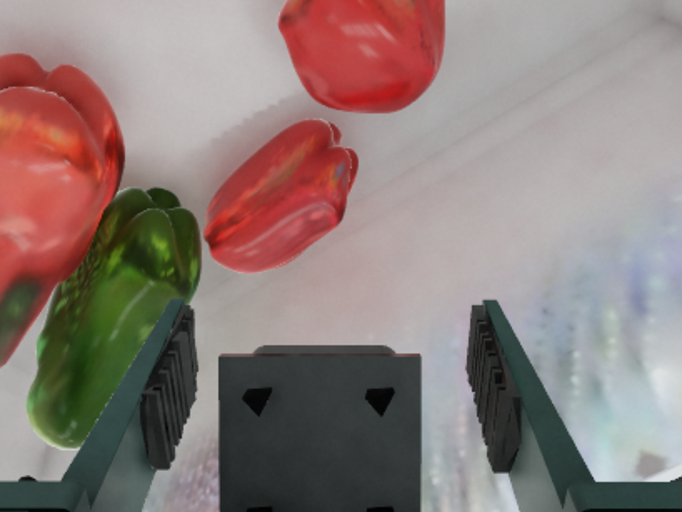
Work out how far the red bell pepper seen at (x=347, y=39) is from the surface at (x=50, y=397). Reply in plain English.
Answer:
A string stretched from the red bell pepper seen at (x=347, y=39) to the surface at (x=50, y=397) would measure 23.3 centimeters.
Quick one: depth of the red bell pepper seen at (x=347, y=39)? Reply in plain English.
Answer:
The range from the camera to the red bell pepper seen at (x=347, y=39) is 26.1 centimeters.
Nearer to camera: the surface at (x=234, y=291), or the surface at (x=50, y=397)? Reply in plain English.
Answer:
Of the surface at (x=234, y=291) and the surface at (x=50, y=397), the camera is closer to the surface at (x=50, y=397).
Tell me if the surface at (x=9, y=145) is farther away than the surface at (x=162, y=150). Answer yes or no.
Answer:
no
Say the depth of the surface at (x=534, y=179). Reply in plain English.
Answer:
The distance between the camera and the surface at (x=534, y=179) comes out to 35.2 centimeters.
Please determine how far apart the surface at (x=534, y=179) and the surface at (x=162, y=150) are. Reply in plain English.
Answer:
The surface at (x=534, y=179) and the surface at (x=162, y=150) sit about 20.7 centimeters from each other.
